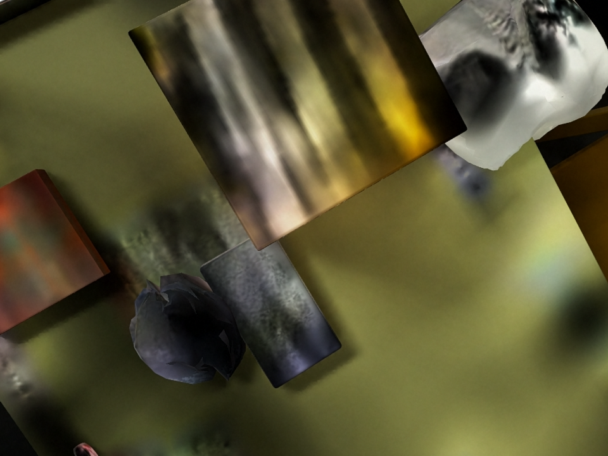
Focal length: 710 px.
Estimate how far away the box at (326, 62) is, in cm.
53.3
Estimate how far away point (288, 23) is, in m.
0.520
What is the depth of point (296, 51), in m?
0.522
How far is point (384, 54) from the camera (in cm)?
53.7
